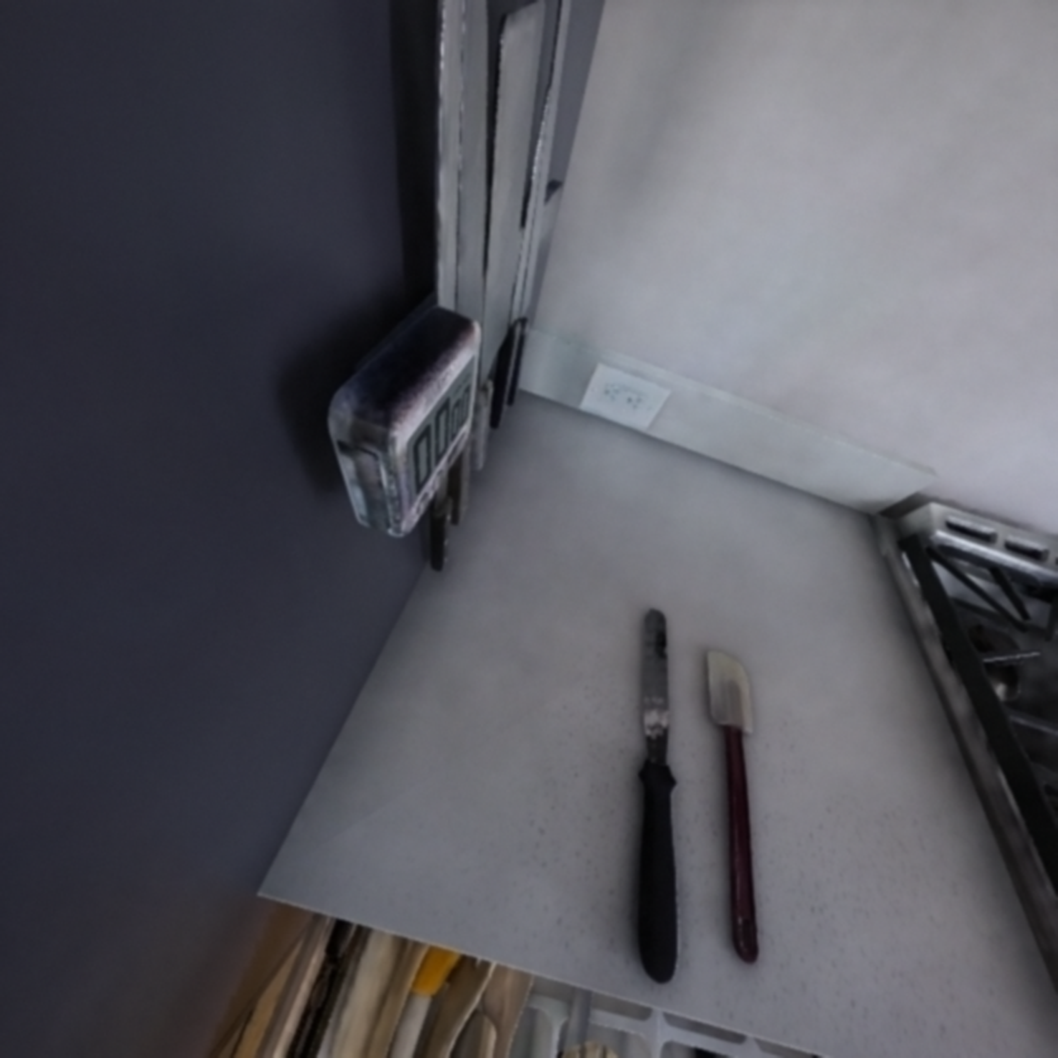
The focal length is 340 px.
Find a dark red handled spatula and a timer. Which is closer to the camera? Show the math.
Dark red handled spatula: pixel (721, 678), depth ≈ 37.8 cm
Timer: pixel (419, 404), depth ≈ 10.9 cm
Compare the depths: 10.9 < 37.8
Closer to the camera: timer
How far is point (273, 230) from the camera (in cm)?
8.6
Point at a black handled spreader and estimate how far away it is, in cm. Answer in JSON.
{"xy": [658, 890], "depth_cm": 26.5}
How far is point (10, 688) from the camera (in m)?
0.067
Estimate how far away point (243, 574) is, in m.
0.118
